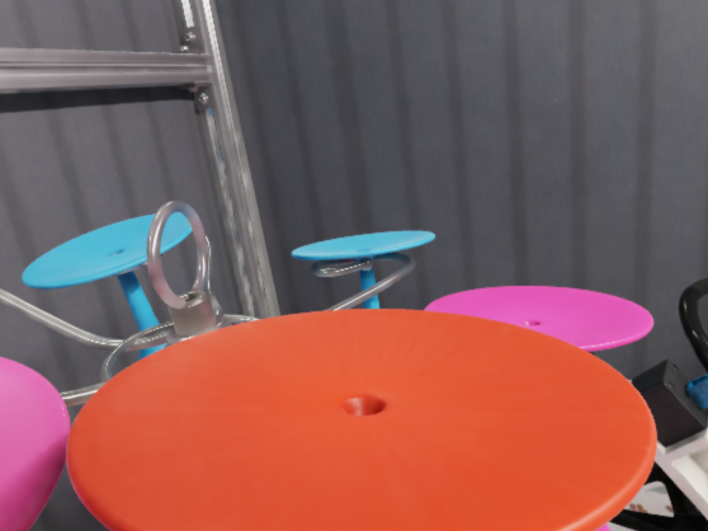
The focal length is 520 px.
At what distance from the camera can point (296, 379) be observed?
85 millimetres

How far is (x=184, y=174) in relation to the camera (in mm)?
596

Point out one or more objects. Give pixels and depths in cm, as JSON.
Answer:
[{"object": "orange wine glass", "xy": [217, 478], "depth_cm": 5.4}, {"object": "blue wine glass", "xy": [86, 255], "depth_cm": 24.4}]

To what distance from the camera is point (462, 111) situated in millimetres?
517

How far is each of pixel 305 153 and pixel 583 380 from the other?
563mm

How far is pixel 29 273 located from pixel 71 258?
0.76 inches

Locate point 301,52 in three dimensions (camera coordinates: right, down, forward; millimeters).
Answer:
(-57, -236, 566)

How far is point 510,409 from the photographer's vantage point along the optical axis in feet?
0.227

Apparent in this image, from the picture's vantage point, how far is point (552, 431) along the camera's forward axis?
0.061m

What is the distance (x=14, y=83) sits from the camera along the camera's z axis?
386mm

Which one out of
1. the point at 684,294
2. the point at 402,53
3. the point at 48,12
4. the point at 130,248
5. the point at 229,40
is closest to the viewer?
the point at 130,248

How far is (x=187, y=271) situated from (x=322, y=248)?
1.200ft

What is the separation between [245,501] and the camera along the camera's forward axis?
50 millimetres

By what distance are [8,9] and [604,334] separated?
488 millimetres

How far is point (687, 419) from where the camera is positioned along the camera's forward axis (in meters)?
0.250

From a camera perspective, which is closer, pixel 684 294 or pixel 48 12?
pixel 684 294

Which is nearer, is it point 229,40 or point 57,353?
point 57,353

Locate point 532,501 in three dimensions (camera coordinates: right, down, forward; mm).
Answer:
(16, 21, 47)
